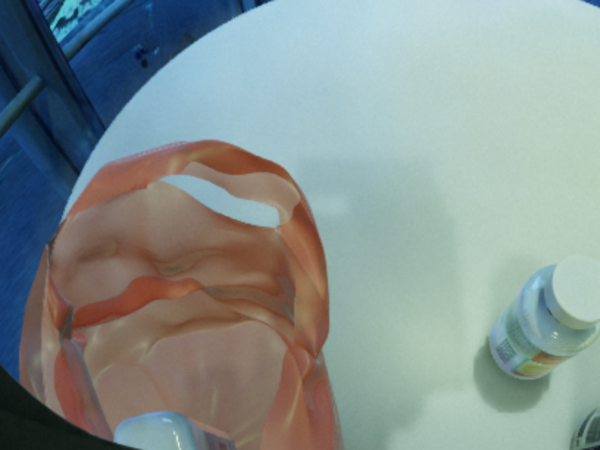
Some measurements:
How far back is pixel <356, 297> relative to pixel <499, 333>, as seen by the camera in centimeters? Leave out the unit. 5.5
need distance pixel <503, 62> to pixel <197, 124>
Answer in centimeters. Leave out the unit. 35.0
Could you estimate how far pixel <321, 88> is from the camera in centimeters? Leave out the unit. 43.1
